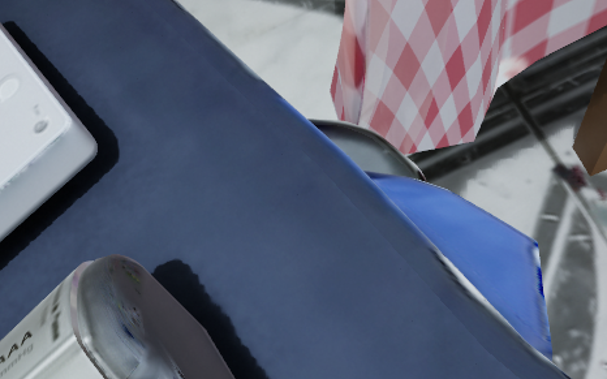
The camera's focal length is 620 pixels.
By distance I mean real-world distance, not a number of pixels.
The distance separating the spot at pixel (x=160, y=125) and the spot at pixel (x=220, y=375) is roughly 8.6 centimetres.
Between the spot at pixel (x=301, y=236) and the spot at pixel (x=220, y=375), the greater distance from the camera belongs to the spot at pixel (x=301, y=236).
In camera coordinates, the spot at pixel (x=100, y=52) has a depth of 20.9 centimetres.
In this image, the depth of the spot at pixel (x=306, y=241) is roughly 15.6 centimetres.
The camera sees the spot at pixel (x=326, y=350) at a depth of 14.3 centimetres.
The picture puts the spot at pixel (x=160, y=125) at a depth of 18.7 centimetres.
distance from the spot at pixel (x=301, y=236) to the spot at pixel (x=317, y=216) is roughly 0.6 centimetres
